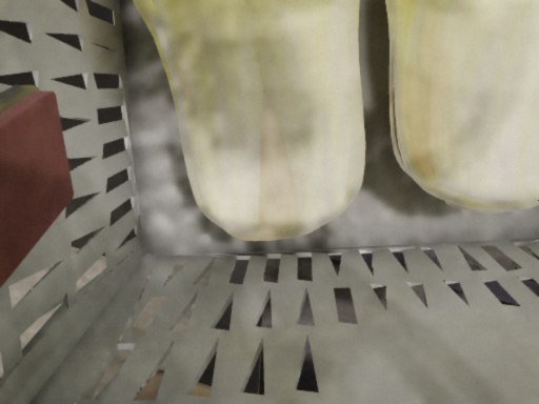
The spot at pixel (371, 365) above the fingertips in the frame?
No.
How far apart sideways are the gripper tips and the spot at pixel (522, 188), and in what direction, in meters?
Looks like 0.083 m right.
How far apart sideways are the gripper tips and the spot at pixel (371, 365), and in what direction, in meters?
Looks like 0.025 m right.
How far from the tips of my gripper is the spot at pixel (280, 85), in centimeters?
approx 9.6 cm
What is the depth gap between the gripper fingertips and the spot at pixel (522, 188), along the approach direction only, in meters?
0.090 m ahead.
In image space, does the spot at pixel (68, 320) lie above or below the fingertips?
In the image, the spot at pixel (68, 320) is below the fingertips.
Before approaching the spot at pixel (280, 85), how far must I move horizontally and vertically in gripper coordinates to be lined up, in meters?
Move 0.006 m left and 0.018 m down.
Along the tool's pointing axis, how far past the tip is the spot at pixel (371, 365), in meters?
0.038 m along the approach axis.
